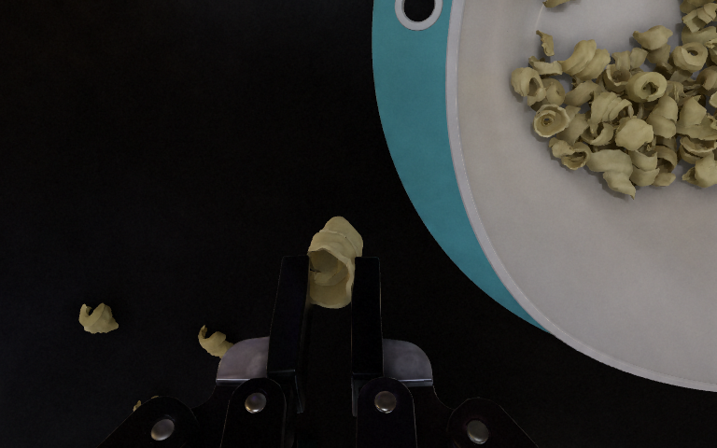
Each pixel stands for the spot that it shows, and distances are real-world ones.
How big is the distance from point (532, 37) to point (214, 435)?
28.6 cm

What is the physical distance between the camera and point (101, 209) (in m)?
0.335

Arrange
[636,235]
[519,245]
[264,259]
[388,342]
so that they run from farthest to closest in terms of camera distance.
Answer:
[264,259] > [636,235] > [519,245] > [388,342]

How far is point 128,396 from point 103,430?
4.8cm

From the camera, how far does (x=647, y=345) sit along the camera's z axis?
8.24 inches

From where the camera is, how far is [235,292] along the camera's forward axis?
14.27 inches

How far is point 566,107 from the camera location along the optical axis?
0.967 feet

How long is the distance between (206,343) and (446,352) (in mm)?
192

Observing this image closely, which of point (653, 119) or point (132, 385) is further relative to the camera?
point (132, 385)

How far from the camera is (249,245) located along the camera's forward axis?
348 mm

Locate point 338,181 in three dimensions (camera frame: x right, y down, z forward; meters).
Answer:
(-0.014, -0.030, 0.330)

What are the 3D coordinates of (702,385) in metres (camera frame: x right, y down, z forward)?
(0.146, 0.069, 0.199)

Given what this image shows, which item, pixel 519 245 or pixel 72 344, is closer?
pixel 519 245

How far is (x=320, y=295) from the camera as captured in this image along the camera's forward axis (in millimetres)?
134

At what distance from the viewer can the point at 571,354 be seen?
389mm

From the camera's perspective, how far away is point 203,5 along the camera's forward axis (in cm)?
28.7

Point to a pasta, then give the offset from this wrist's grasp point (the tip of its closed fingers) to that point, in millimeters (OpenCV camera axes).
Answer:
(638, 129), offset (172, -72, 135)

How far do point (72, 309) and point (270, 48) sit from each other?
0.837 feet
